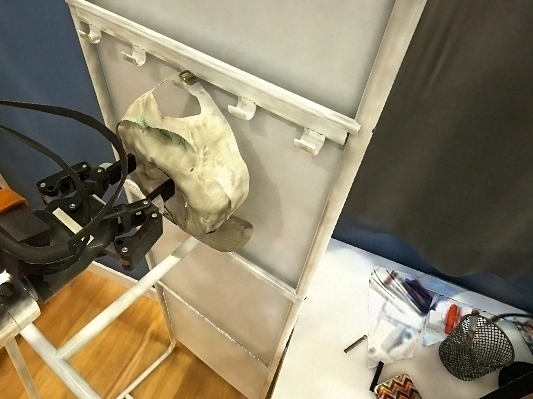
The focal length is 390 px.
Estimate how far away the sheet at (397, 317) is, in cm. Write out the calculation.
Real size ≈ 12.9 cm
Endpoints: (368, 316), (425, 318)
Size in the image = sqrt((425 - 368)^2 + (318 - 316)^2) = 57 px
Distance from the camera = focal length * real size / size in the image = 390 * 12.9 / 57 = 88.3 cm
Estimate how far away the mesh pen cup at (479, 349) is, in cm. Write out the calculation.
Real size ≈ 12.9 cm
Endpoints: (457, 377), (498, 326)
Size in the image = sqrt((498 - 457)^2 + (377 - 326)^2) = 65 px
Distance from the camera = focal length * real size / size in the image = 390 * 12.9 / 65 = 77.4 cm
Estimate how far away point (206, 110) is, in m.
0.388
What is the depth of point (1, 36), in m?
1.024
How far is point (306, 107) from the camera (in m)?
0.336
